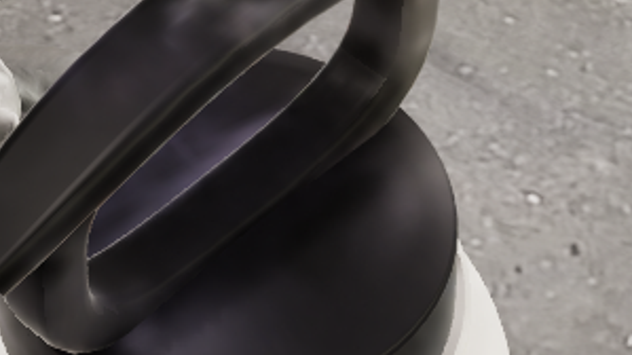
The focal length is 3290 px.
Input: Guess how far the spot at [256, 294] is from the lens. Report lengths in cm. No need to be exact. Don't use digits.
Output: forty-seven centimetres
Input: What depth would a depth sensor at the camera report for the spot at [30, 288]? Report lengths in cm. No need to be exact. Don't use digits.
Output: forty-four centimetres
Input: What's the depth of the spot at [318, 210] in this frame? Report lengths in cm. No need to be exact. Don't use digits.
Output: forty-eight centimetres
